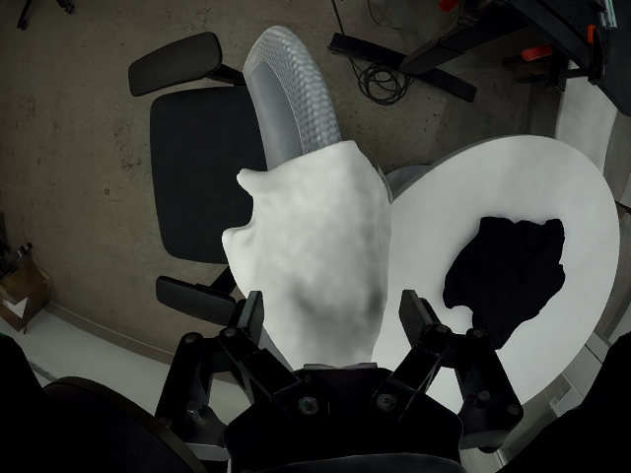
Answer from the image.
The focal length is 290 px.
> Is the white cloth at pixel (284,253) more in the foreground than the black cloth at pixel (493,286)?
Yes
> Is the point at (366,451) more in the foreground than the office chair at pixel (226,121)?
Yes
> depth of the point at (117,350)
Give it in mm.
1345 mm
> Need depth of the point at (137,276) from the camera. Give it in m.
1.30 m
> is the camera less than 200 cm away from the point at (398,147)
Yes
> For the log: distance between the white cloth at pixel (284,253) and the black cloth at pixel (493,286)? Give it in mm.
401 mm
